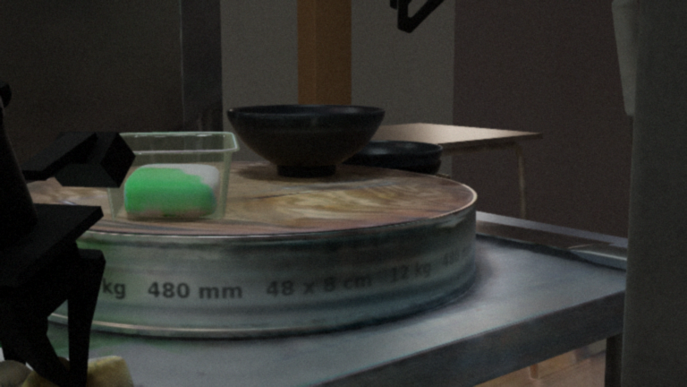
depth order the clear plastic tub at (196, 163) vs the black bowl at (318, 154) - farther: The black bowl
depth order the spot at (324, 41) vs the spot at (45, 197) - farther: The spot at (324, 41)
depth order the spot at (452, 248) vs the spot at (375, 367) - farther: The spot at (452, 248)
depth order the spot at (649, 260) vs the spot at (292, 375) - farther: The spot at (292, 375)
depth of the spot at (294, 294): 66.8 cm
